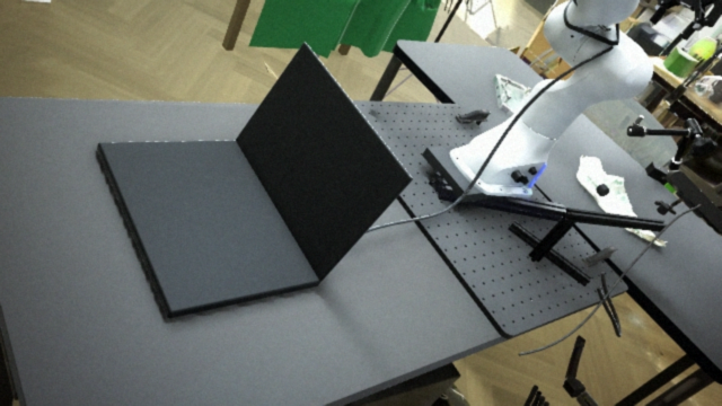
| closest to lens, the point at (634, 173) or the point at (313, 148) | The point at (313, 148) |
| farther from viewpoint the black hinged panels @ (275, 202) vs the point at (476, 84) | The point at (476, 84) |
| deeper object, the point at (386, 140) vs the point at (465, 349) | The point at (386, 140) |
| camera range to the point at (49, 144) | 36 inches |
| distance from camera to the point at (60, 170) | 35 inches |
